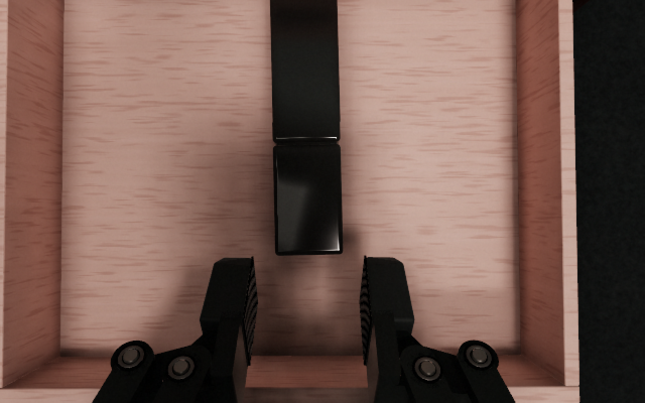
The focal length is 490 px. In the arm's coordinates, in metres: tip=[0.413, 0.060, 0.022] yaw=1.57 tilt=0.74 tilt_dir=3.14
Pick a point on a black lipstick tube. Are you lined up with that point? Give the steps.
Black lipstick tube: at (293, 180)
Spot straight below the gripper: (312, 258)
Error right in the picture: about -0.005 m
Error up in the picture: about 0.024 m
Picture right, in the arm's axes = (cos(yaw), sin(yaw)) = (cos(1.57), sin(1.57)) = (0.001, 1.000)
Picture up, in the arm's axes = (-sin(yaw), cos(yaw)) = (-1.000, 0.001)
Move = error right * picture right + error up * picture up = -0.005 * (0.001, 1.000) + 0.024 * (-1.000, 0.001) = (-0.024, -0.005) m
Target = tip + move = (0.413, 0.060) + (-0.024, -0.005) = (0.389, 0.055) m
Distance to move = sqrt((-0.024)^2 + (-0.005)^2) = 0.025 m
Lined up (within 0.02 m)? 0.025 >= 0.02, so no
